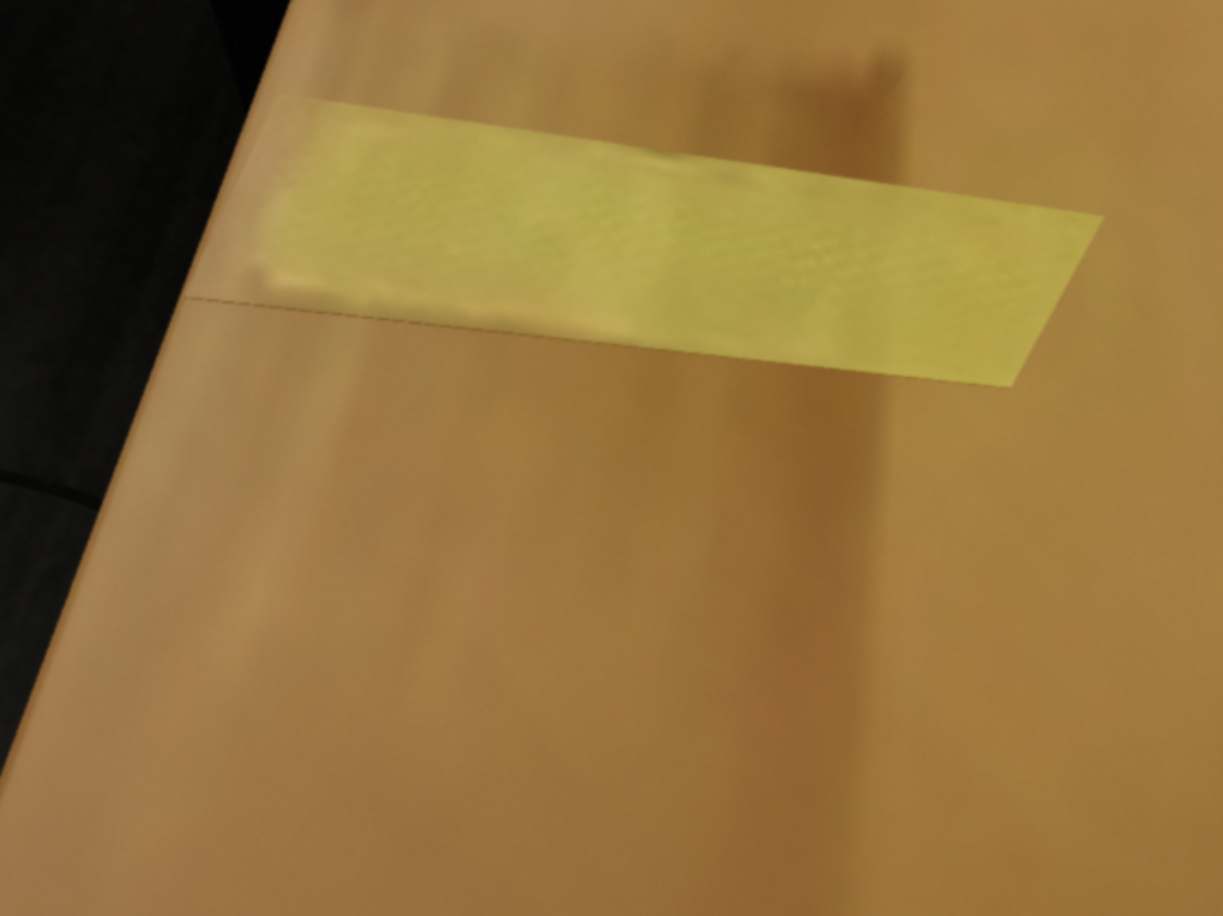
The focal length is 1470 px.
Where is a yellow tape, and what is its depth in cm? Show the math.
Pixel: (662, 273)
Opposite edges: (231, 195), (1065, 288)
Apparent span = √((1065 − 231)² + (288 − 195)²) = 839 px
Actual span ≈ 8.8 cm
Depth = focal length × actual span / apparent span = 1470 × 8.8 / 839 = 15.4 cm
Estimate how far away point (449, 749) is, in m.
0.126
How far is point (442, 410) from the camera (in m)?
0.143
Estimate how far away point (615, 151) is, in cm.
16.0
